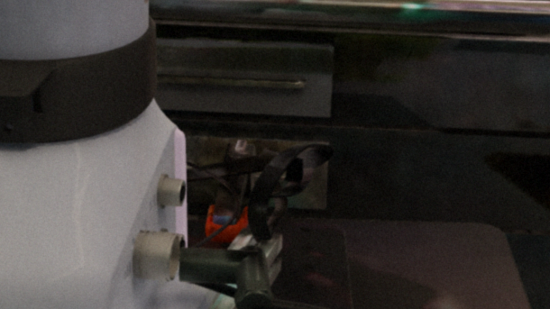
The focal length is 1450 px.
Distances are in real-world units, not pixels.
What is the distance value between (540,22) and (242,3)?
0.685ft

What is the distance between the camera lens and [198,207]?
113.8cm

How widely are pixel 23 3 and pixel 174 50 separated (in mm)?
437

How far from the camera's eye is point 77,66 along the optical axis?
0.665 metres

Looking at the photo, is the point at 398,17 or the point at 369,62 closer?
the point at 398,17

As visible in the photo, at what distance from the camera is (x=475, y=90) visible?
1.090m

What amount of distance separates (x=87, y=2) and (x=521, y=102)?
51.1cm

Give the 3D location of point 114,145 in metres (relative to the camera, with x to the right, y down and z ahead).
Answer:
(-0.075, -0.004, 0.680)

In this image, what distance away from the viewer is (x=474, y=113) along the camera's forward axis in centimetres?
109.8

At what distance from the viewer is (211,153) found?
3.663 feet

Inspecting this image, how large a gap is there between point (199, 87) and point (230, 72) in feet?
0.087

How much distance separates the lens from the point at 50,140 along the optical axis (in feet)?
2.165

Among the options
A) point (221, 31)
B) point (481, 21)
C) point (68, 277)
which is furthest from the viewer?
point (221, 31)

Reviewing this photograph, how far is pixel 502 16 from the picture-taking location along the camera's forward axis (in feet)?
3.324

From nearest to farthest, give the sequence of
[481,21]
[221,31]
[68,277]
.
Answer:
[68,277] → [481,21] → [221,31]

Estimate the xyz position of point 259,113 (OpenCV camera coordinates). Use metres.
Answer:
(-0.012, -0.032, 1.102)

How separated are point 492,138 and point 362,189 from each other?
10.8cm

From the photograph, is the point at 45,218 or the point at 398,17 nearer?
the point at 45,218

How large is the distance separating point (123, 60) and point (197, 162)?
443 millimetres

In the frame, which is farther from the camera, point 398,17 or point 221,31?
point 221,31

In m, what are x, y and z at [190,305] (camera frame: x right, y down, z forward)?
(-0.042, 0.076, 0.723)

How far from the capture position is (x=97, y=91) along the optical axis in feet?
2.198

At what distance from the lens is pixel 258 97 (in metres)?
1.097
